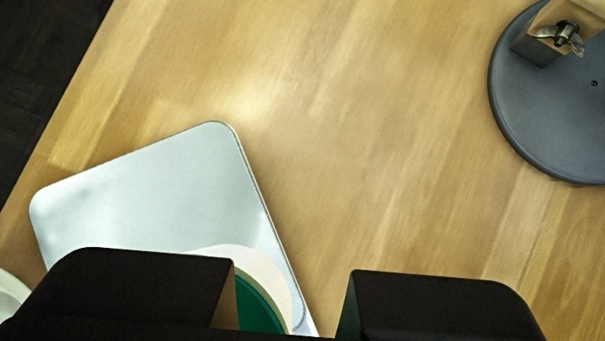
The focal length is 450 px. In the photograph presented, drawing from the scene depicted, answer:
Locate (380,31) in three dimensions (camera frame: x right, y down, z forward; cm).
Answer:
(6.0, -10.7, 34.8)

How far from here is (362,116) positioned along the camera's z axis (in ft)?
1.112

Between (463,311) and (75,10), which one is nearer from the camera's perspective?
(463,311)

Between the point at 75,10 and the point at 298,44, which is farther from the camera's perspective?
the point at 75,10

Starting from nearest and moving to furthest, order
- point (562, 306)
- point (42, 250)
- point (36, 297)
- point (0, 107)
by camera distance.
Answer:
1. point (36, 297)
2. point (42, 250)
3. point (562, 306)
4. point (0, 107)

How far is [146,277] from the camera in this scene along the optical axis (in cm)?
4.8

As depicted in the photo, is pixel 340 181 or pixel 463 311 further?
pixel 340 181

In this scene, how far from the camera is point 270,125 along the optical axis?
0.337 metres

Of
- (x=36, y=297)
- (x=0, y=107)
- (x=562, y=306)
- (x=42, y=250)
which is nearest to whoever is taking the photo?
(x=36, y=297)

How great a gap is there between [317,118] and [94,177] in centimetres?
16.1

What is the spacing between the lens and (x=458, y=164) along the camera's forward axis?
0.334 meters

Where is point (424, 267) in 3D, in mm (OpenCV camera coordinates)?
(88, 70, 324)

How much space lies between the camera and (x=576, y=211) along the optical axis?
13.01 inches

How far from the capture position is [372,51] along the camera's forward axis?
34.6 cm

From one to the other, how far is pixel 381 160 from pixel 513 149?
0.099 m

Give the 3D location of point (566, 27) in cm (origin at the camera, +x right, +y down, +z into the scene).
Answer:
(16.2, -8.7, 27.6)

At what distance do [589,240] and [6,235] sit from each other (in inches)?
16.59

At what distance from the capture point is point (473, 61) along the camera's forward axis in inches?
13.61

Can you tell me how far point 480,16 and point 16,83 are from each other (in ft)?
3.629

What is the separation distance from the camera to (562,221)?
12.97 inches

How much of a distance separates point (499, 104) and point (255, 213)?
0.195 meters

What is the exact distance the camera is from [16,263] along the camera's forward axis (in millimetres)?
322

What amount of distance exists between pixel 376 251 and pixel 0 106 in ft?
3.600
